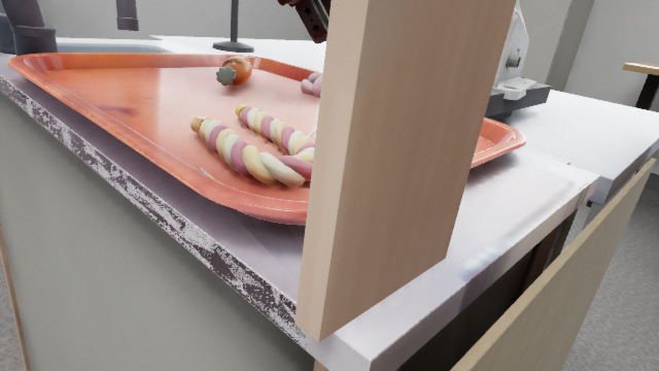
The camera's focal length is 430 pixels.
Of pixel <174, 247> and the carrot at <233, 66>, the more remote from the camera is the carrot at <233, 66>.
Of pixel <227, 158> and pixel <53, 301>, the more remote from the camera is pixel <53, 301>.
Of pixel <250, 176> and pixel <395, 308>, the more remote from the camera is pixel <250, 176>.
Of pixel <227, 367> and pixel <526, 261>, the more remote from the camera is pixel <526, 261>.
